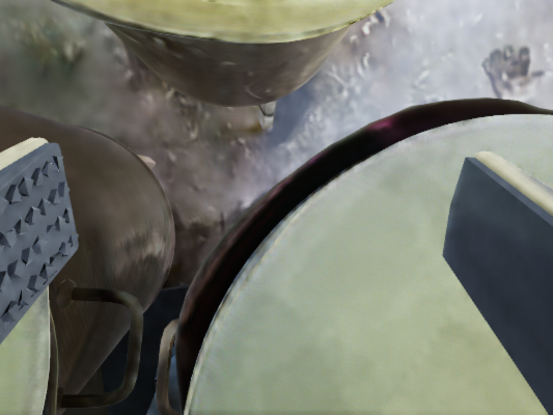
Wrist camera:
Which one is farther, camera-wise: the spot at column 532, row 287 or the spot at column 381, row 143?
[a] the spot at column 532, row 287
[b] the spot at column 381, row 143
Answer: [b]
Which one is farther, camera-wise: the spot at column 394, row 104 or the spot at column 465, row 323?
[a] the spot at column 394, row 104
[b] the spot at column 465, row 323
Answer: [a]
Which one is farther, camera-wise: the spot at column 375, row 14 or the spot at column 469, row 139?
[a] the spot at column 375, row 14
[b] the spot at column 469, row 139
Answer: [a]
Estimate the camera's range to the large brown cylinder near column 219, row 311.
[a] 23.2 cm
[b] 13.9 cm
Answer: [a]
what is distance of the spot at column 295, row 343 to the camera
[a] 49.0 cm
[b] 22.5 cm
Answer: [b]
If you measured straight from the spot at column 532, row 287 to the spot at column 381, row 143 with a ruler, what would you get?
[a] 183.1 cm
[b] 41.9 cm
[c] 87.6 cm
[d] 20.0 cm
Answer: [d]
